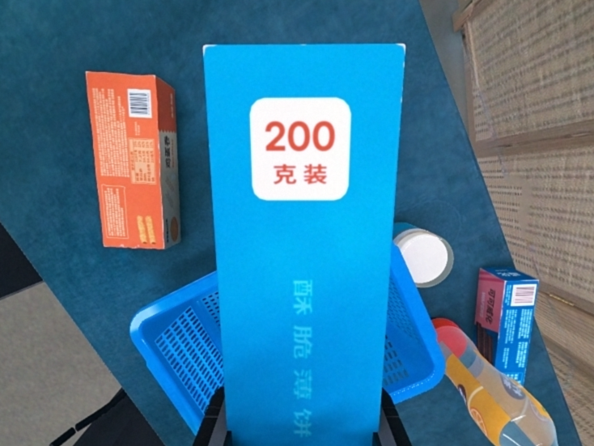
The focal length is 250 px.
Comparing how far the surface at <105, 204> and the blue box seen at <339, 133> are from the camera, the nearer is the blue box seen at <339, 133>.
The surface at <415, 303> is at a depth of 31cm.
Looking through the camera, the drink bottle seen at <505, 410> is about 27cm away.
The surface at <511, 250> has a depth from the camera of 95cm.
